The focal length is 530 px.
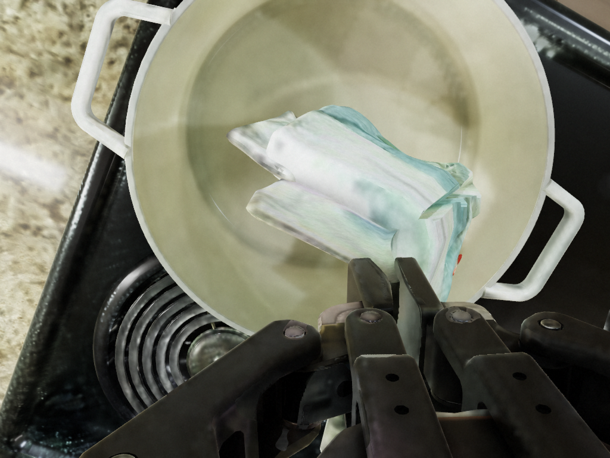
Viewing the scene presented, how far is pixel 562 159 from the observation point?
1.446 feet

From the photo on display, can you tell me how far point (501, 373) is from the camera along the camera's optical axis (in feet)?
0.315

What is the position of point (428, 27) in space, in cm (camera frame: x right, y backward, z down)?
(8.8, -37.6, -14.3)

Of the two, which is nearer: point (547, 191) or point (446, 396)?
point (446, 396)

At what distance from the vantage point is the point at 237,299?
14.13 inches

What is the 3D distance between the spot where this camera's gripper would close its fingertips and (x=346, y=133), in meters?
0.097

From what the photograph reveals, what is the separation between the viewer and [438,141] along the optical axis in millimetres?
410

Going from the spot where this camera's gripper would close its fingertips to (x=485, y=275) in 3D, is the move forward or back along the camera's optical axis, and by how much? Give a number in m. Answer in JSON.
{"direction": "forward", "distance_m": 0.172}

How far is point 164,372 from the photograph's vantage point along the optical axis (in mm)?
466

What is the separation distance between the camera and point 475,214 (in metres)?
0.302

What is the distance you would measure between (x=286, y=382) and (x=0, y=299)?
489 millimetres

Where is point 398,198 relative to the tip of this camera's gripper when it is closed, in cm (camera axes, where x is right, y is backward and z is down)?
(1.3, -3.7, -3.0)

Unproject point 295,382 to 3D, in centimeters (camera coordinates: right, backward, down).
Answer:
(-0.2, -11.6, 3.4)

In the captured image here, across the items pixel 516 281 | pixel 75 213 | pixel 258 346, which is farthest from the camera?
pixel 516 281

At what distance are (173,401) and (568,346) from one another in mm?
82

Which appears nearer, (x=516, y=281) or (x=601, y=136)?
(x=601, y=136)

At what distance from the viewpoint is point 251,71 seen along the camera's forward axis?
38.7 cm

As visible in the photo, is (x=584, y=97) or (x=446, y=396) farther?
(x=584, y=97)

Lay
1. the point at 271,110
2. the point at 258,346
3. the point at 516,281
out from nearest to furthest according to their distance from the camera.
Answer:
the point at 258,346, the point at 271,110, the point at 516,281

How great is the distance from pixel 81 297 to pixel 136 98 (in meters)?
0.237

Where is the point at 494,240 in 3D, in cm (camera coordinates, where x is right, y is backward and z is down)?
(12.6, -35.1, 0.7)

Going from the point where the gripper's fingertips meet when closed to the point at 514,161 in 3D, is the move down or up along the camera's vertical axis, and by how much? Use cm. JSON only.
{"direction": "up", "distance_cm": 6.2}

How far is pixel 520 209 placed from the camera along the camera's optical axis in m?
0.335

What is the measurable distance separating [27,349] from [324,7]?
377mm

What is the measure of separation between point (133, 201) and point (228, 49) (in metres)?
0.142

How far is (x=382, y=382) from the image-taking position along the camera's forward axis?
9.3 cm

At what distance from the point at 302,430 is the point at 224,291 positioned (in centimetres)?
24.1
